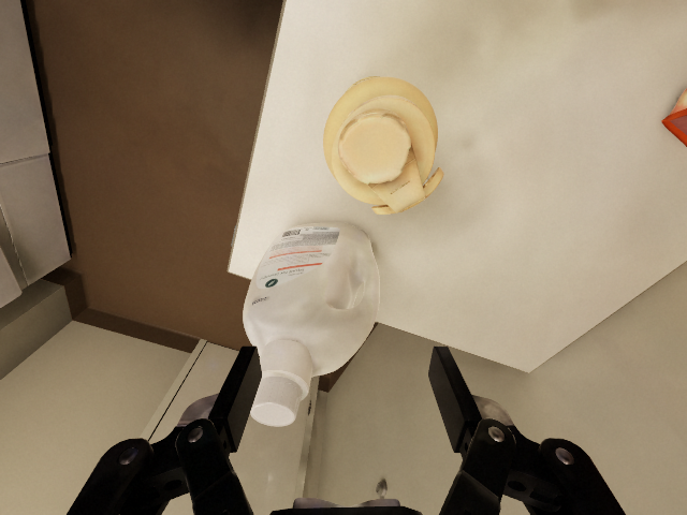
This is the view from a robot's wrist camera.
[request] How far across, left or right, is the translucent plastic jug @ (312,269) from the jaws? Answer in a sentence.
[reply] Lining my fingers up with the translucent plastic jug @ (312,269) takes a sideways move of 1.6 inches to the left.
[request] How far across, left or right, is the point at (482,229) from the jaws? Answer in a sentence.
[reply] Lining my fingers up with the point at (482,229) takes a sideways move of 9.3 inches to the right.
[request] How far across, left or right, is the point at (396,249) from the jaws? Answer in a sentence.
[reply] Lining my fingers up with the point at (396,249) takes a sideways move of 3.8 inches to the right.
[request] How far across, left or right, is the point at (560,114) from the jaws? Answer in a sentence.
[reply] Lining my fingers up with the point at (560,114) takes a sideways move of 11.5 inches to the right.
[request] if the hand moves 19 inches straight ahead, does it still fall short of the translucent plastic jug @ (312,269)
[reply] no
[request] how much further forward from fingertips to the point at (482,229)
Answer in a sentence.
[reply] The gripper's remaining advance to be level with the point at (482,229) is 12.7 inches.
